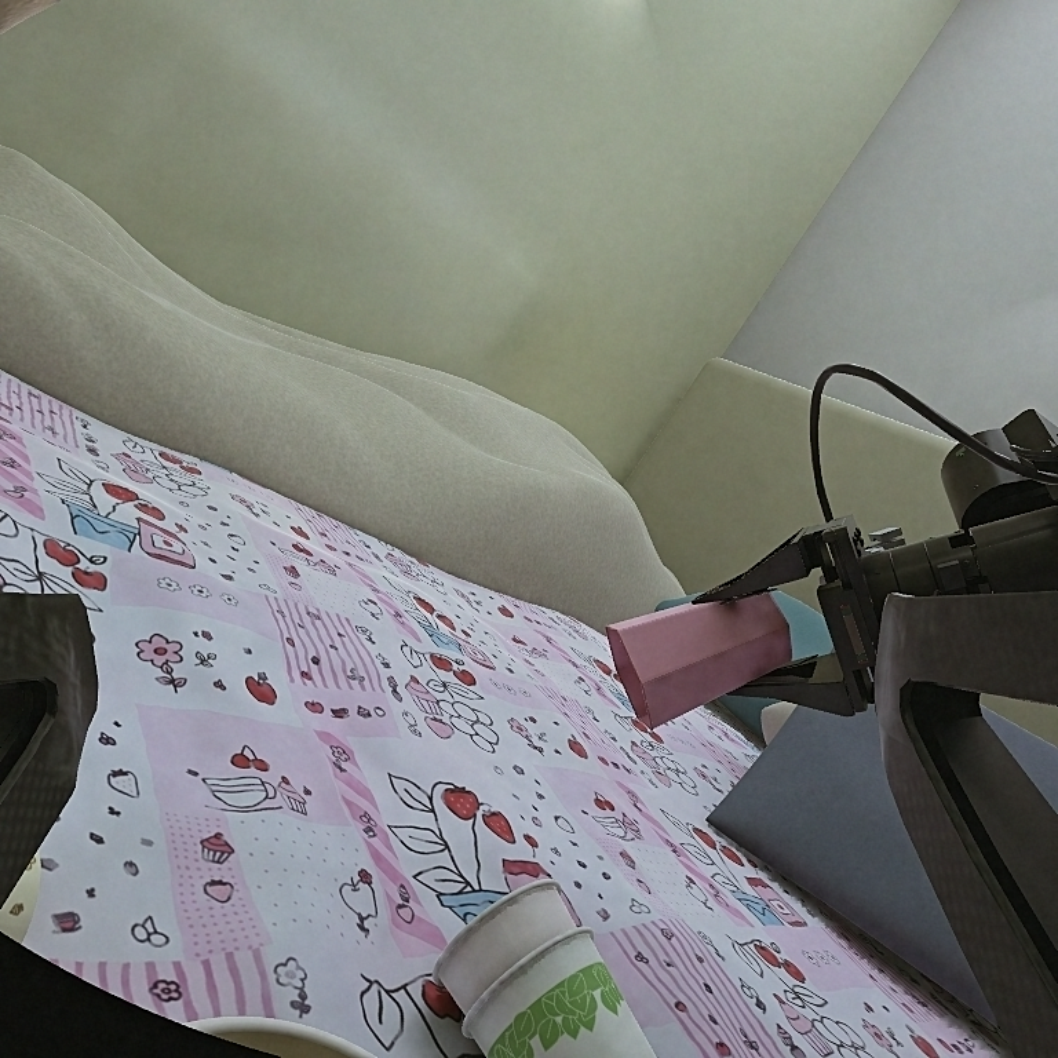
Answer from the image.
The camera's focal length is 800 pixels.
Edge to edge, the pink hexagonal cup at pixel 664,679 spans 5.8 centimeters.
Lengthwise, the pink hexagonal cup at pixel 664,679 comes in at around 11.2 centimeters.
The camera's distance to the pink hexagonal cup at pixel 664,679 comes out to 45.9 centimeters.
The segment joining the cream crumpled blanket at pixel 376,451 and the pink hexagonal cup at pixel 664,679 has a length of 72.4 centimeters.
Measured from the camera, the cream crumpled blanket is 109.6 centimeters away.
